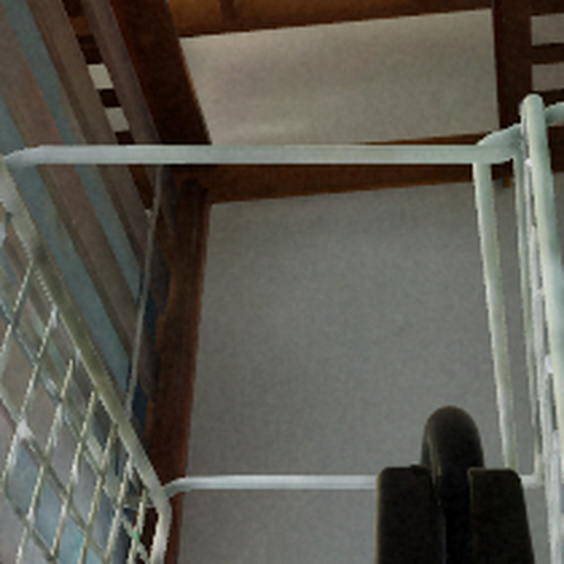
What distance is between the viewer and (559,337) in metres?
0.35

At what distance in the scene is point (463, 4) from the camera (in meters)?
1.91

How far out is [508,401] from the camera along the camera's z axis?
538 millimetres

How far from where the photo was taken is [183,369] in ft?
6.47

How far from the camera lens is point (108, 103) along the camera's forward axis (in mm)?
2048
